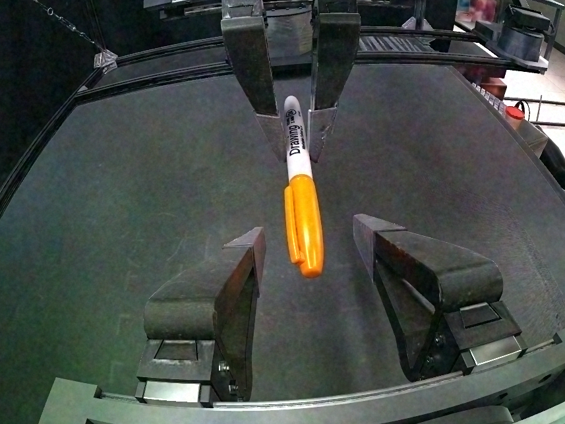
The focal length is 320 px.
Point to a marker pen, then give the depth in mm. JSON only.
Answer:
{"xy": [291, 130], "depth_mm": 179}

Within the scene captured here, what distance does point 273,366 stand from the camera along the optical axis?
0.678 ft

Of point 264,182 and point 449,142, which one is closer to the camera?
point 264,182

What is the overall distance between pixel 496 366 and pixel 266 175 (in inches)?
11.64

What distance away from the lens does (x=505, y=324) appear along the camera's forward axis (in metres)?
0.065

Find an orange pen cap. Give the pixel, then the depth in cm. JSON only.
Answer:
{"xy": [296, 205], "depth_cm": 14.0}

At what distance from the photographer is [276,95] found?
0.453m

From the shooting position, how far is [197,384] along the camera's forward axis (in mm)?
65

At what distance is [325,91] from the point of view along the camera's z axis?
150mm

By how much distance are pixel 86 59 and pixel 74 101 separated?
13.7cm

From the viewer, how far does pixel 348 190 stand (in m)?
0.312

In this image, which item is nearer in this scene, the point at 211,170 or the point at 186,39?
the point at 211,170

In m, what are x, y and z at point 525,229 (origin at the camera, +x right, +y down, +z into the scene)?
(0.240, 0.020, 0.256)

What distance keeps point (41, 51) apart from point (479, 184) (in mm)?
724

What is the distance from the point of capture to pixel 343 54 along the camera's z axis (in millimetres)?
137

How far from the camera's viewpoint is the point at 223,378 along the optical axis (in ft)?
0.251

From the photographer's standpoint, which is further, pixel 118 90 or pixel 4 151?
pixel 118 90

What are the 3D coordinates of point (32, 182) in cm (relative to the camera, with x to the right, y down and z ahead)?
(-37.5, -4.0, 38.0)

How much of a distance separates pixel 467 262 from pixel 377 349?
154 mm
